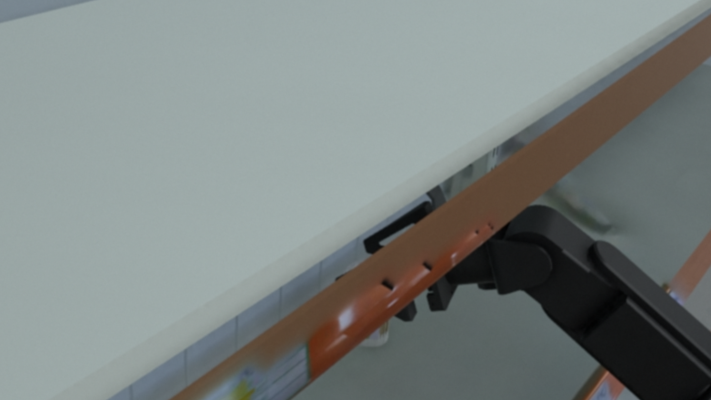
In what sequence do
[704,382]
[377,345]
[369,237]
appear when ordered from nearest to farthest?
[704,382]
[369,237]
[377,345]

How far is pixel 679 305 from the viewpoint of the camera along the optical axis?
0.789 metres

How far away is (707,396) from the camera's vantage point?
2.457ft

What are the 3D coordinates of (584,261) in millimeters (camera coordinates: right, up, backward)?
(198, -53, -773)

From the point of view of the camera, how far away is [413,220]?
0.885m

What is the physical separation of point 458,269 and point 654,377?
0.634 feet

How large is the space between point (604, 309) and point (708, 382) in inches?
4.12

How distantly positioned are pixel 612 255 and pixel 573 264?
0.042 m

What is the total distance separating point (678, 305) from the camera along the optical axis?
0.789 metres

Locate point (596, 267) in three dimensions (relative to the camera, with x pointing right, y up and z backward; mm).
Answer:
(209, -59, -773)

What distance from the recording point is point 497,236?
31.91 inches

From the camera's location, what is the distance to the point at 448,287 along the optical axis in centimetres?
82.3

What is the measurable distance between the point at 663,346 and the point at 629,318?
0.120 ft

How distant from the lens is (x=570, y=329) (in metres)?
0.801

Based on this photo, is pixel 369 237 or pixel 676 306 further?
pixel 369 237

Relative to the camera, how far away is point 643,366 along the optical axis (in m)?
0.774

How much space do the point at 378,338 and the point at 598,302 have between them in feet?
0.934

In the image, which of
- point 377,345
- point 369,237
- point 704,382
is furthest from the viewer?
point 377,345

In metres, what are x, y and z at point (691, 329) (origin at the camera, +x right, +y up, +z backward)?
(0.290, -0.112, -0.769)

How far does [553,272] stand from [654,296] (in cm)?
9.0

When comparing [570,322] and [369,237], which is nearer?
[570,322]

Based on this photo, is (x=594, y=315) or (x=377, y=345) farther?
(x=377, y=345)

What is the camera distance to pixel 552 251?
2.527ft
